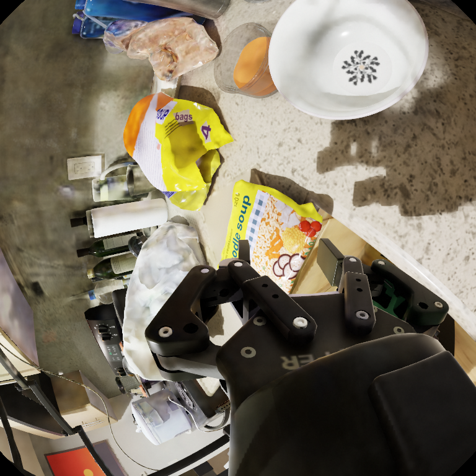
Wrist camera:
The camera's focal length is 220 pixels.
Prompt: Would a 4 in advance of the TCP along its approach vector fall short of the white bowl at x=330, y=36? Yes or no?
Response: no

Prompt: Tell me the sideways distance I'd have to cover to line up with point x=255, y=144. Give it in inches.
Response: left by 0.5 in

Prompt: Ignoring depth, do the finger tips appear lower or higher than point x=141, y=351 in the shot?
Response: higher

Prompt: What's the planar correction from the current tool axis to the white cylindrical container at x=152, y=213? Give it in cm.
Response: left by 25.7 cm / down by 6.6 cm

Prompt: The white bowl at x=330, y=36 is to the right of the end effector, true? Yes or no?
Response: yes

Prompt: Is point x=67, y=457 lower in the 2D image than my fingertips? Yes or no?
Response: yes

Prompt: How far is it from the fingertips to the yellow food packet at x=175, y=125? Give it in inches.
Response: ~11.3 in

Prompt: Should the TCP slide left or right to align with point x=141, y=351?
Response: left

